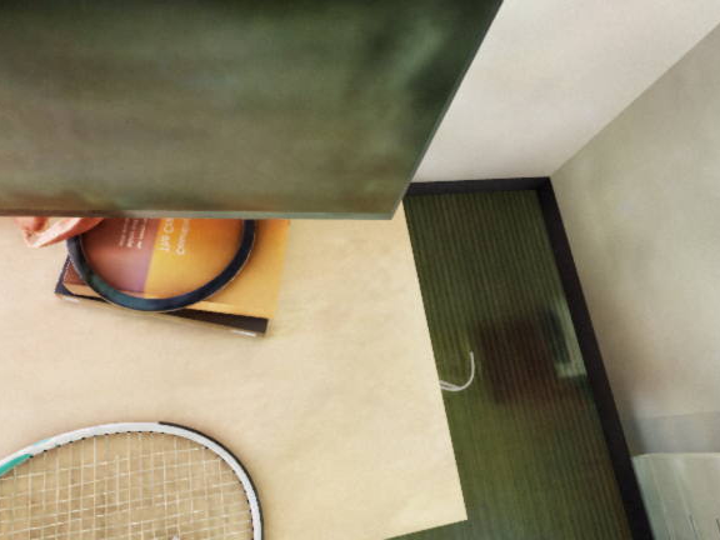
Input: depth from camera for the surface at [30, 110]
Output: around 0.42 m
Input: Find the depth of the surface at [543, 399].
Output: around 1.60 m
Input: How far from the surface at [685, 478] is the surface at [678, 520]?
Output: around 0.12 m
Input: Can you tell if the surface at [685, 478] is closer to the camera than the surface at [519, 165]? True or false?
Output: true
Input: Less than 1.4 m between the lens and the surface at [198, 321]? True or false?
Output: true
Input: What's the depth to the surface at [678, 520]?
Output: around 1.27 m
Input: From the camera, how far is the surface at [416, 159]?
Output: around 0.52 m
